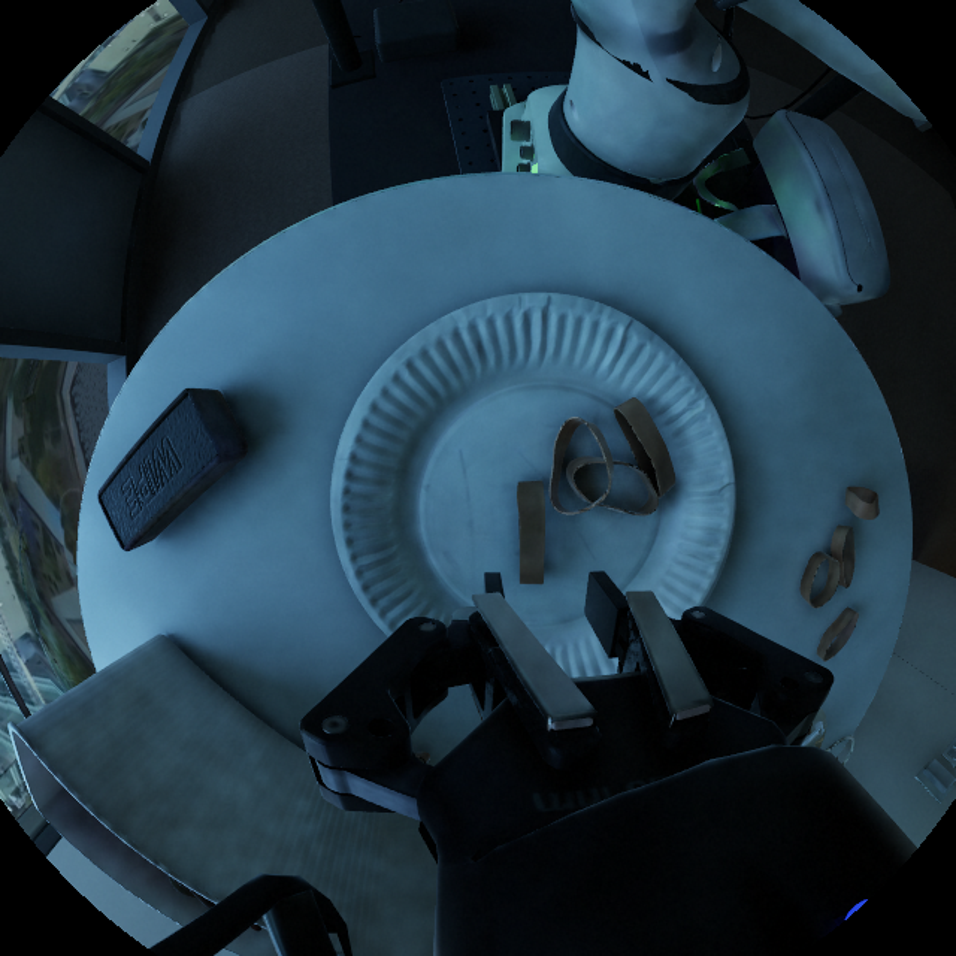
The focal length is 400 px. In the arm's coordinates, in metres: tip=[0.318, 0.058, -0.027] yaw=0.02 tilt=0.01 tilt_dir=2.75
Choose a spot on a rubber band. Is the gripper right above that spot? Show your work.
Rubber band: at (532, 539)
Going straight down, the gripper lands at: (532, 562)
Offset right in the image: about -0.001 m
Offset up in the image: about 0.013 m
Image right, in the arm's axes = (cos(yaw), sin(yaw)) = (cos(0.02), sin(0.02)) = (1.000, 0.020)
Image up, in the arm's axes = (-sin(yaw), cos(yaw)) = (-0.020, 1.000)
Move = offset right * image right + offset up * image up = -0.001 * (1.000, 0.020) + 0.013 * (-0.020, 1.000) = (-0.001, 0.013) m
Goal = tip + move = (0.318, 0.058) + (-0.001, 0.013) = (0.317, 0.071) m
Distance to move = sqrt((-0.001)^2 + 0.013^2) = 0.013 m
Lined up (within 0.02 m)? 0.013 < 0.02, so yes
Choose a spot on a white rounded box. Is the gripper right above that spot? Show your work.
White rounded box: at (811, 229)
Going straight down, the gripper lands at: (532, 562)
Offset right in the image: about 0.242 m
Offset up in the image: about 0.251 m
Image right, in the arm's axes = (cos(yaw), sin(yaw)) = (cos(0.02), sin(0.02)) = (1.000, 0.020)
Image up, in the arm's axes = (-sin(yaw), cos(yaw)) = (-0.020, 1.000)
Move = offset right * image right + offset up * image up = 0.242 * (1.000, 0.020) + 0.251 * (-0.020, 1.000) = (0.237, 0.256) m
Goal = tip + move = (0.318, 0.058) + (0.237, 0.256) = (0.555, 0.314) m
Distance to move = sqrt(0.237^2 + 0.256^2) = 0.349 m
Lined up (within 0.02 m)? 0.349 >= 0.02, so no
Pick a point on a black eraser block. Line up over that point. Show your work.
Black eraser block: at (135, 519)
Going straight down, the gripper lands at: (532, 562)
Offset right in the image: about -0.250 m
Offset up in the image: about 0.015 m
Image right, in the arm's axes = (cos(yaw), sin(yaw)) = (cos(0.02), sin(0.02)) = (1.000, 0.020)
Image up, in the arm's axes = (-sin(yaw), cos(yaw)) = (-0.020, 1.000)
Move = offset right * image right + offset up * image up = -0.250 * (1.000, 0.020) + 0.015 * (-0.020, 1.000) = (-0.250, 0.010) m
Goal = tip + move = (0.318, 0.058) + (-0.250, 0.010) = (0.068, 0.068) m
Distance to move = sqrt((-0.250)^2 + 0.010^2) = 0.250 m
Lined up before moving (within 0.02 m)? 0.250 >= 0.02, so no
